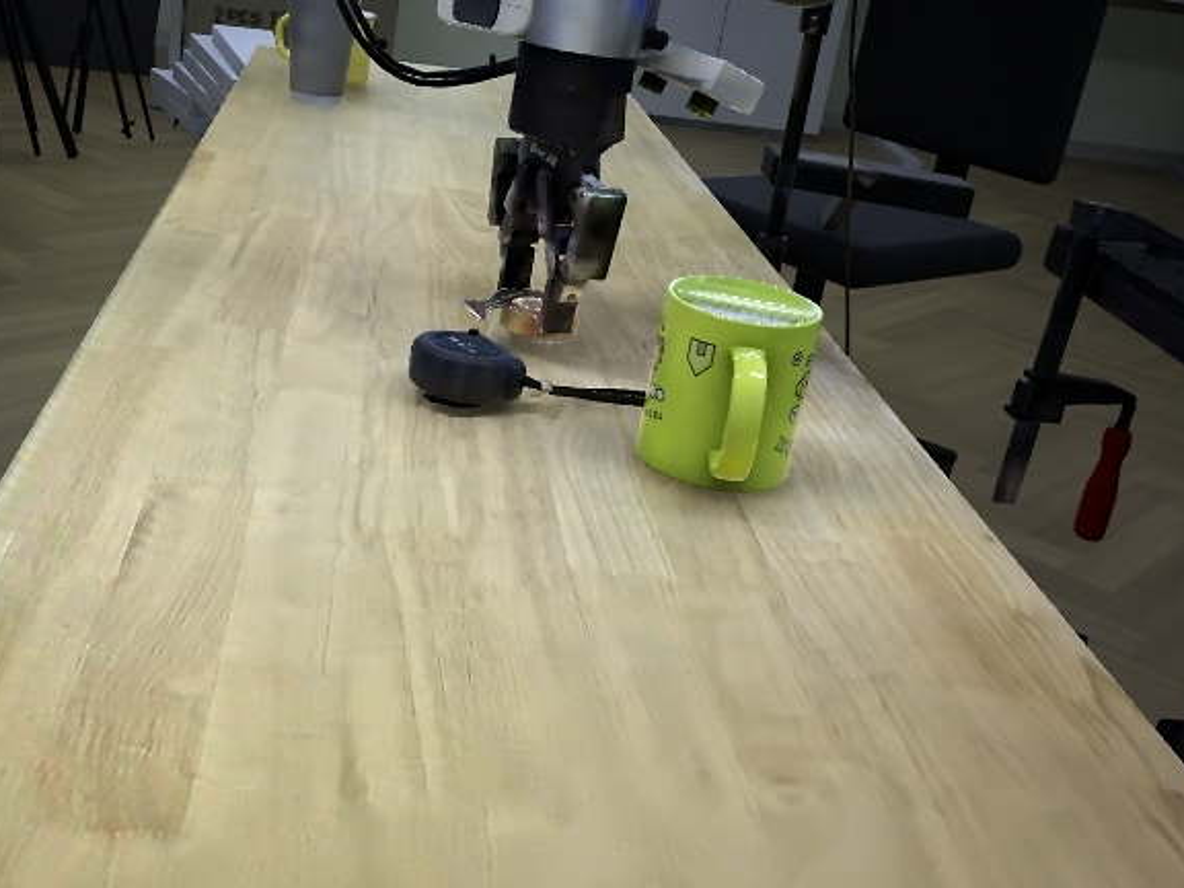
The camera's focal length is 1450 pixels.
Need depth of the dark blue tape measure from the camera. A rough figure will do. Tell me briefly.
About 0.82 meters from the camera.
How far away from the viewer does the green mug @ (741, 432) sit? A rough figure will do. Tell me briefly.
Roughly 0.73 meters.
Quick check: how far is the green mug @ (741, 432) from the dark blue tape measure @ (473, 368)? A rough figure will do. Tell me briefly.
Roughly 0.17 meters in a straight line.
0.2 meters of clearance, enough for the green mug @ (741, 432)?
Yes.
